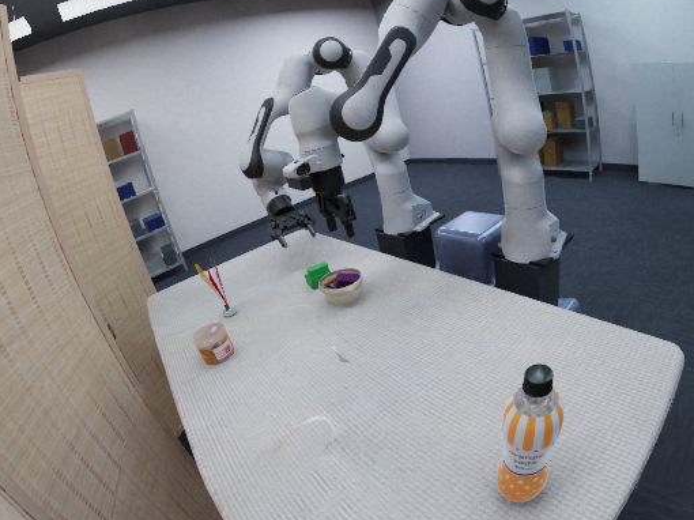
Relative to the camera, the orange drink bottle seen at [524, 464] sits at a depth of 33 cm.
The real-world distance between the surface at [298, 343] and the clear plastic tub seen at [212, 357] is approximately 20 cm.
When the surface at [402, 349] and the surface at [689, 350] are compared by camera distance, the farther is the surface at [689, 350].
